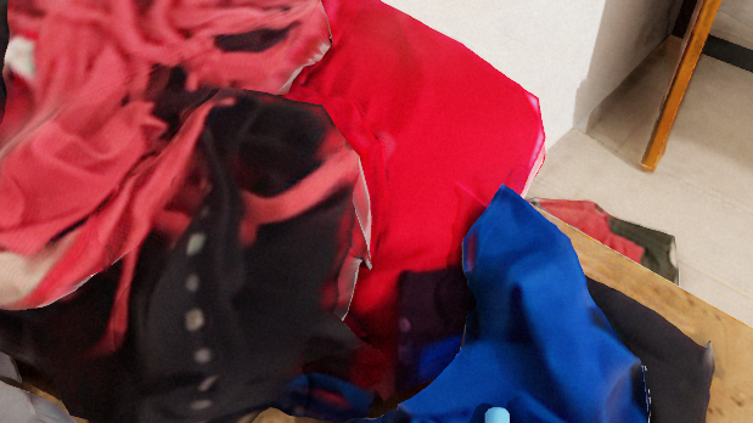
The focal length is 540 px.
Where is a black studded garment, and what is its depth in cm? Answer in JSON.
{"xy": [170, 395], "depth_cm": 20.0}
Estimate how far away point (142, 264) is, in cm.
21.3
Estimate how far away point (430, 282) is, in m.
0.243
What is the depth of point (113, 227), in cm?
21.1
